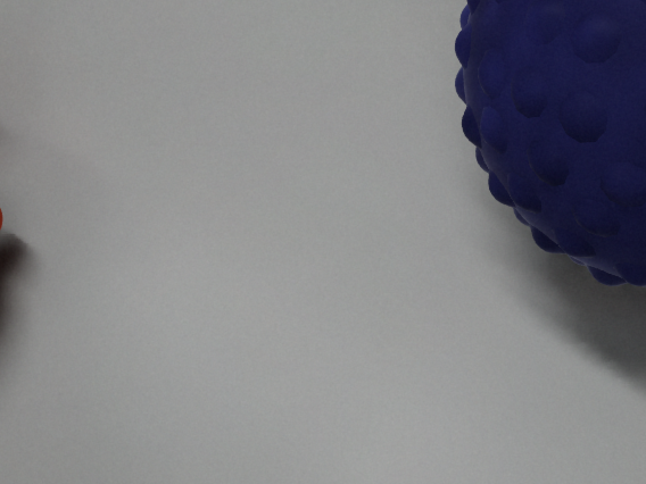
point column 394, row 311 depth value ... 31.0 cm
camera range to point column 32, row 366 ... 32.0 cm
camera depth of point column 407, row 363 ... 30.6 cm
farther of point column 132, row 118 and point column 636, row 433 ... Point column 132, row 118
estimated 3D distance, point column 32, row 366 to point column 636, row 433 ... 12.4 cm
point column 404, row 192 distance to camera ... 31.9 cm
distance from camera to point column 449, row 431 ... 29.9 cm
